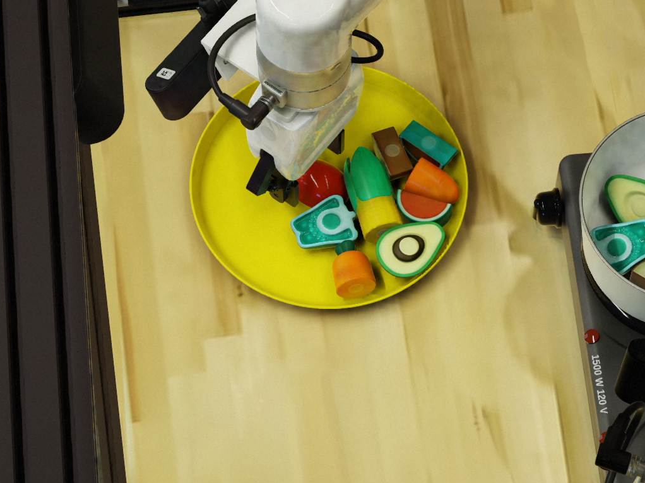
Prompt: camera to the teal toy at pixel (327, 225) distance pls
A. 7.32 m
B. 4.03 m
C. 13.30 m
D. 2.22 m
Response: D

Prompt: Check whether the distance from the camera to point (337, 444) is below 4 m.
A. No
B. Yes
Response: B

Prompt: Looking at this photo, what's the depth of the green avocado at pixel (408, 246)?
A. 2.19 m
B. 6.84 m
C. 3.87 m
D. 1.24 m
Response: A

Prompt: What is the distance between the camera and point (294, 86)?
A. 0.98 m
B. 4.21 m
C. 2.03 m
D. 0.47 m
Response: C

